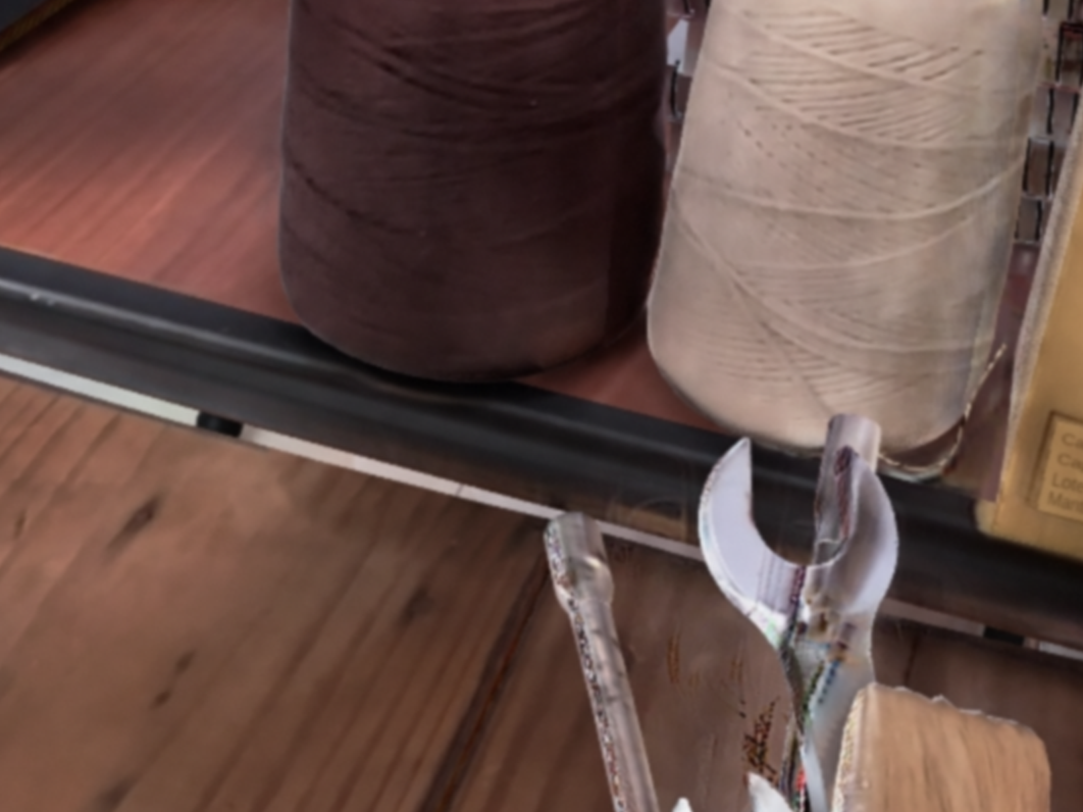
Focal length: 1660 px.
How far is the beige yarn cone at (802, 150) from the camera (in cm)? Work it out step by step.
Physical span ≈ 10.3 cm
Edges: (683, 128), (1019, 192)
Span in pixels = √((1019 - 683)² + (192 - 128)²) = 342 px
Distance = focal length × physical span / span in pixels = 1660 × 10.3 / 342 = 50.0 cm
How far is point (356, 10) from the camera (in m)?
0.501
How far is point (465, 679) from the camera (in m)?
0.540
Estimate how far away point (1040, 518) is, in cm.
50.1
